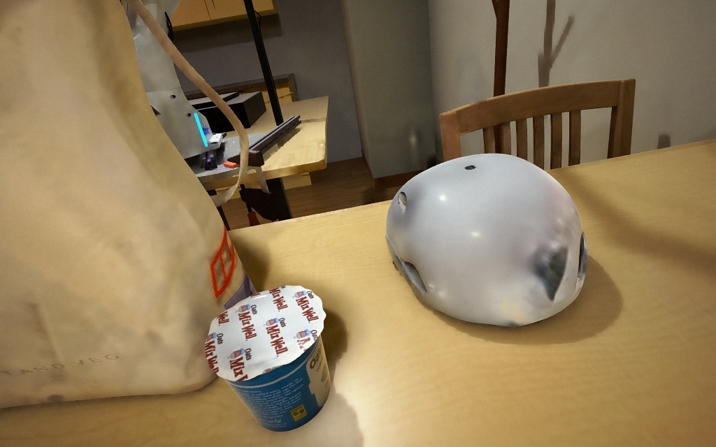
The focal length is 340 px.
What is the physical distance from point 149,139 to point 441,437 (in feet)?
1.109

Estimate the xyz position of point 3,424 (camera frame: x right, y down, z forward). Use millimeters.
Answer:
(-343, 195, 325)

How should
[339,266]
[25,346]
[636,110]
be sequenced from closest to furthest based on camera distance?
[25,346] → [339,266] → [636,110]

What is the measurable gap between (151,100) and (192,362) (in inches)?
23.62

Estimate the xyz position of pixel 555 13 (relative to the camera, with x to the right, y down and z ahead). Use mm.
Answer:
(651, -693, 1109)

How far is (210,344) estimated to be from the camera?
0.259 m

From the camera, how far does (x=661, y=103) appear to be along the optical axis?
0.827 metres

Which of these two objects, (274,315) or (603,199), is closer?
(274,315)

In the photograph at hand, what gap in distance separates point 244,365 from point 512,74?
1561mm

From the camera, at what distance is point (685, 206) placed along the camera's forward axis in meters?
0.471

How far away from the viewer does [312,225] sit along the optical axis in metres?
0.597

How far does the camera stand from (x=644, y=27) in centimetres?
83.2

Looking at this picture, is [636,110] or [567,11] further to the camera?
[567,11]

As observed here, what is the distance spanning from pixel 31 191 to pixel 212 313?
175 mm

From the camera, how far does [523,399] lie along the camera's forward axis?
26.9 centimetres

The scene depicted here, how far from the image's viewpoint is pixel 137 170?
268 millimetres

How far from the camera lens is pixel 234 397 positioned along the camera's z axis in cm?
31.2
